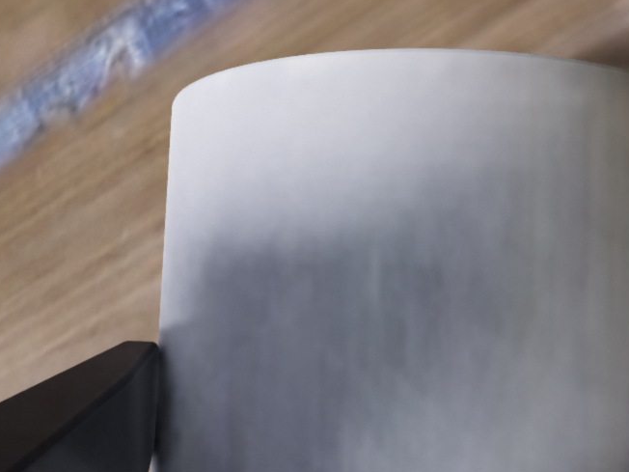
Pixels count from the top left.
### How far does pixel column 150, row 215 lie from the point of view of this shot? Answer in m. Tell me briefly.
Close to 0.266 m.

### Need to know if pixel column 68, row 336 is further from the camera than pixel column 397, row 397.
Yes.

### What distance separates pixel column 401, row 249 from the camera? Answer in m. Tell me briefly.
0.086 m.

